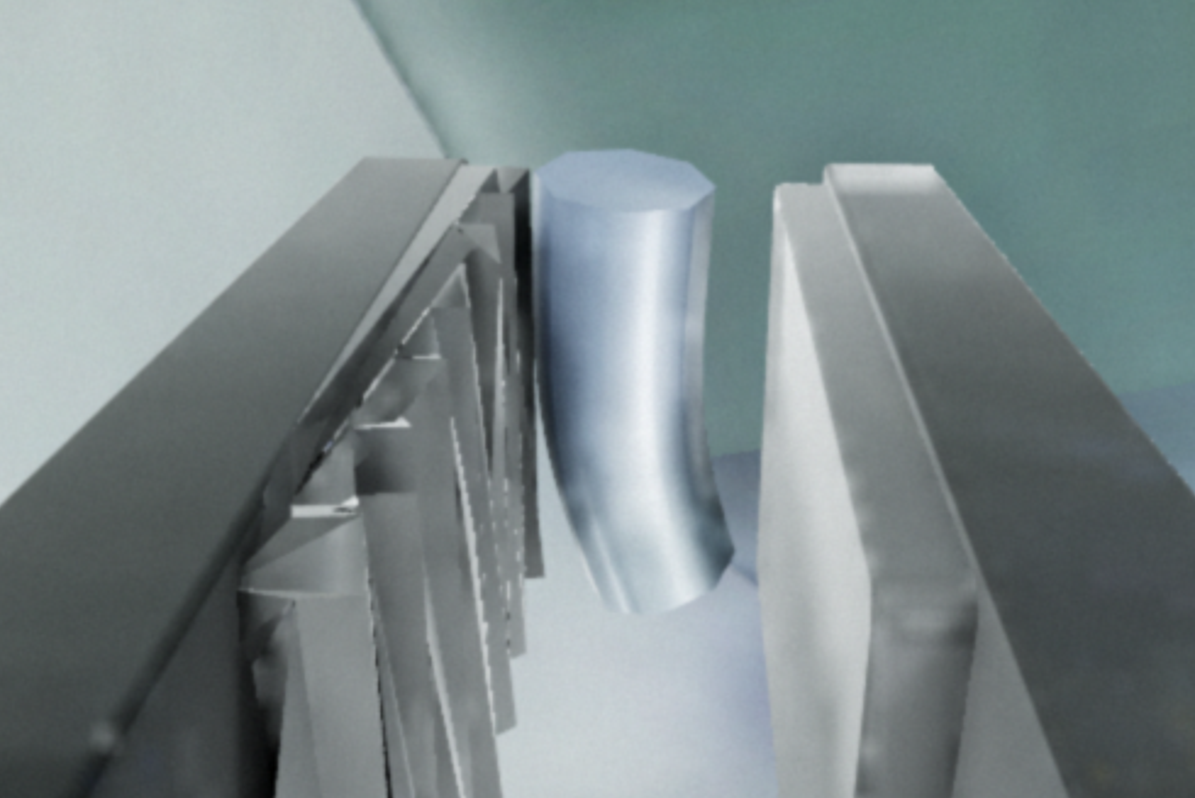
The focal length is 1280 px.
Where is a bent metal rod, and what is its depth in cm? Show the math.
Pixel: (649, 447)
Endpoints: (619, 149), (641, 614)
Span in pixels = √((641 - 619)² + (614 - 149)²) = 466 px
Real span ≈ 2.8 cm
Depth = focal length · real span / span in pixels = 1280 · 2.8 / 466 = 7.7 cm
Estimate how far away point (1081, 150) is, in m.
0.103
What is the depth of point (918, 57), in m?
0.103
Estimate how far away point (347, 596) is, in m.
0.036
